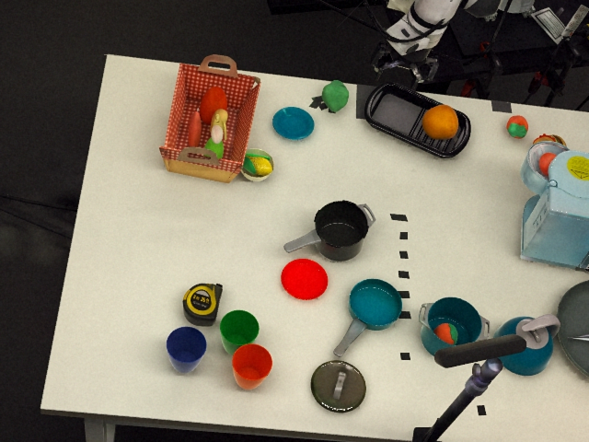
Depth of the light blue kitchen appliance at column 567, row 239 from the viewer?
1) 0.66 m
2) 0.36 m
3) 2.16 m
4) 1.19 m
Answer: 3)
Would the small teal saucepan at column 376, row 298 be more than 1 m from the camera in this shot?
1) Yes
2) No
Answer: 1)
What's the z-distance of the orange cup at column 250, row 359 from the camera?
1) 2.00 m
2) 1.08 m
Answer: 1)
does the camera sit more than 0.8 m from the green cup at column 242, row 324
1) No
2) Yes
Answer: 2)
